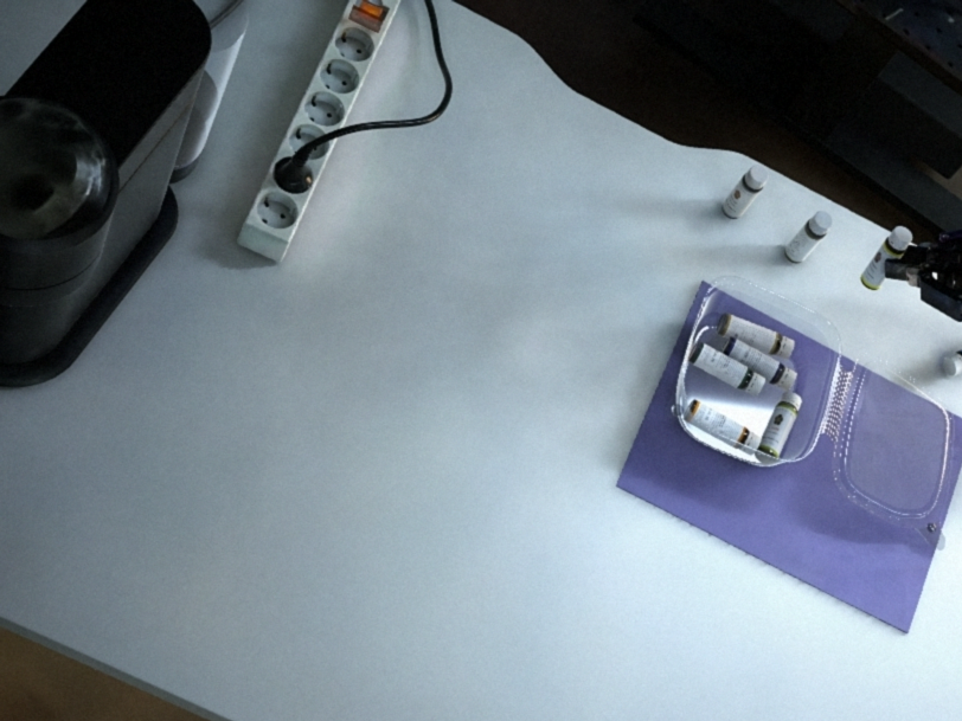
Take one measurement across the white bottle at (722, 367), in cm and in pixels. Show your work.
Actual span ≈ 6.6 cm
Opposite edges: (691, 350), (749, 381)
Span in pixels = √((749 − 691)² + (381 − 350)²) = 66 px
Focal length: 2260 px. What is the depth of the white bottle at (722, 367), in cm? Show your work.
Depth = focal length × actual span ÷ span in pixels = 2260 × 6.6 ÷ 66 = 226.0 cm
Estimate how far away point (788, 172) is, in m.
3.349
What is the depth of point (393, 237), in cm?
220.0
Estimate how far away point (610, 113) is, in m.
2.353
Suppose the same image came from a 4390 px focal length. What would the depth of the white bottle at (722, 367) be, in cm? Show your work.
Depth = focal length × actual span ÷ span in pixels = 4390 × 6.6 ÷ 66 = 439.0 cm
